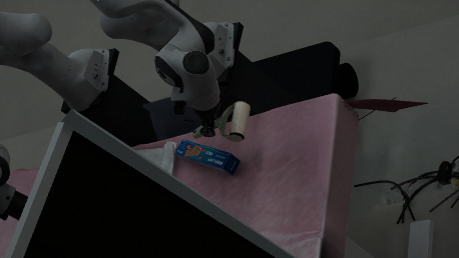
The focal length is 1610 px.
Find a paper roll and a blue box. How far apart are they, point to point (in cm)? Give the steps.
Paper roll: at (242, 110), depth: about 442.4 cm
Blue box: at (218, 158), depth: about 455.2 cm
Gap across the image: about 14.6 cm
Depth gap = 455.2 - 442.4 = 12.8 cm
Distance = sqrt(gap across the image^2 + depth gap^2) = sqrt(14.6^2 + 12.8^2) = 19.4 cm
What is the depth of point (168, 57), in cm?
425.5
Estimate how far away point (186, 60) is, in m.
4.206
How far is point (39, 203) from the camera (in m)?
3.350
